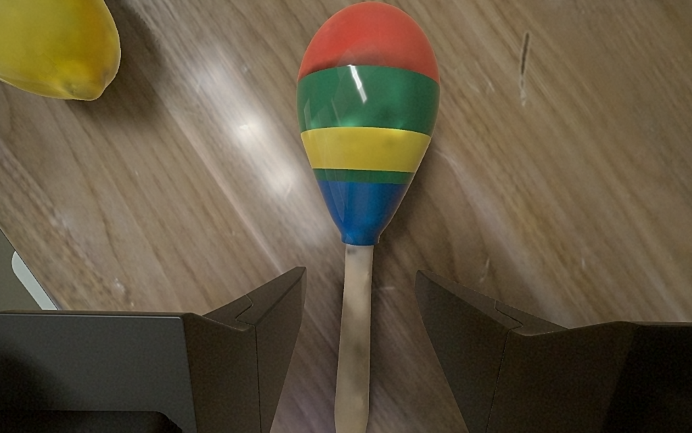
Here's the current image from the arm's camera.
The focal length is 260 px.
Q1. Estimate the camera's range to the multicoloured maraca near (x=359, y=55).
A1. 81mm

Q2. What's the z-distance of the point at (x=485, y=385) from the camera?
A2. 64mm

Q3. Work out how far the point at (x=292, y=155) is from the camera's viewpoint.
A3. 140mm

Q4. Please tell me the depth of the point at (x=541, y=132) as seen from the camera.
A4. 140mm

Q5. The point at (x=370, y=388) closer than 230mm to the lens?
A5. Yep

